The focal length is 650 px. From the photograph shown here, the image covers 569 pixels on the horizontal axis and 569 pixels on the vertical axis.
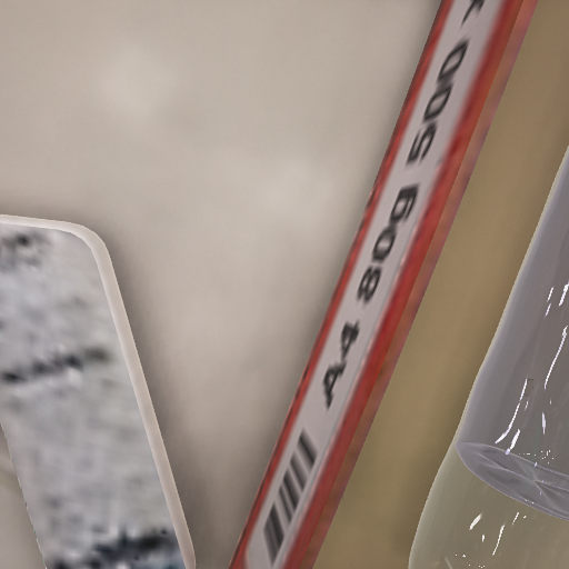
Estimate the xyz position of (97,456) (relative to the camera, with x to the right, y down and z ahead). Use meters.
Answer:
(-0.062, 0.057, 0.215)

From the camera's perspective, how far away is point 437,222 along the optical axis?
0.166 m

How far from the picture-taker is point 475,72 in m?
0.173

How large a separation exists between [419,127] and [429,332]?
0.252ft

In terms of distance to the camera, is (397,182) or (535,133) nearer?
(397,182)

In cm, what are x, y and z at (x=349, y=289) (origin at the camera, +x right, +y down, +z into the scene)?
(2.2, 0.2, 22.0)

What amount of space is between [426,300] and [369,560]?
104 mm

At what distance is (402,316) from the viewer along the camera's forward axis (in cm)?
16.9

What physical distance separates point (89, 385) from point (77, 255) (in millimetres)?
43

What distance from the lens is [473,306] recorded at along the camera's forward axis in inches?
9.39

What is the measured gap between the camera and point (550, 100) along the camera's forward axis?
9.00 inches

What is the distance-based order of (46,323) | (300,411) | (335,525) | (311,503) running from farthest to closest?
(335,525) → (300,411) → (46,323) → (311,503)

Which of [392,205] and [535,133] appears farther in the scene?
[535,133]

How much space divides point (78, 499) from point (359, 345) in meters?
0.109

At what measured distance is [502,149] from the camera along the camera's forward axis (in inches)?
9.06

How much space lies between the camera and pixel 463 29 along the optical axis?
192 mm

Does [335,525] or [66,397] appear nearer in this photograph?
[66,397]

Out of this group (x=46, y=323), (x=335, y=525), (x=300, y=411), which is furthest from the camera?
(x=335, y=525)

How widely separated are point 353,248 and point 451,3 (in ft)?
0.283

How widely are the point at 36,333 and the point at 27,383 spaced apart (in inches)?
0.67

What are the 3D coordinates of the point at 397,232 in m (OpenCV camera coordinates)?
(0.033, -0.015, 0.192)

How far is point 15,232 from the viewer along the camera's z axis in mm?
202

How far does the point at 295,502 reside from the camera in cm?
20.1
